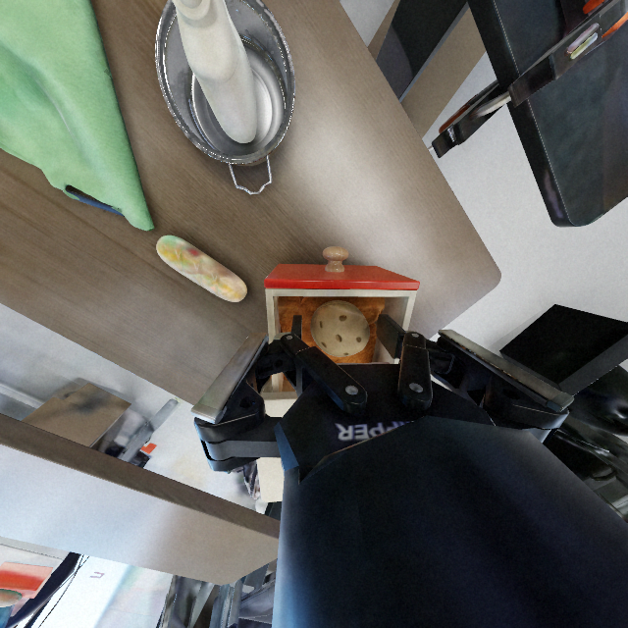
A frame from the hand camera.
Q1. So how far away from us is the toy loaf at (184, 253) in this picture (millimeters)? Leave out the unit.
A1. 192

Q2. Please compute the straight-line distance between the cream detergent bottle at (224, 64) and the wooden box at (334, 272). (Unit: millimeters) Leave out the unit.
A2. 140

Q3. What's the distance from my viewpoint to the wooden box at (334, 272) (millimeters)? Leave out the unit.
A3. 166

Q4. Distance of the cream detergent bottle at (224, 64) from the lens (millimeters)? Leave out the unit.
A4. 108

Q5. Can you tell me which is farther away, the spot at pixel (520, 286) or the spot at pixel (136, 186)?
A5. spot at pixel (520, 286)

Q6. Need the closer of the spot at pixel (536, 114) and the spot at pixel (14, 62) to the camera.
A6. spot at pixel (14, 62)

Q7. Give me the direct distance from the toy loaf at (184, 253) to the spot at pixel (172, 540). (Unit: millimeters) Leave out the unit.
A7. 304

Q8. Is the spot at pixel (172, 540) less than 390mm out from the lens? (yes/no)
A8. yes

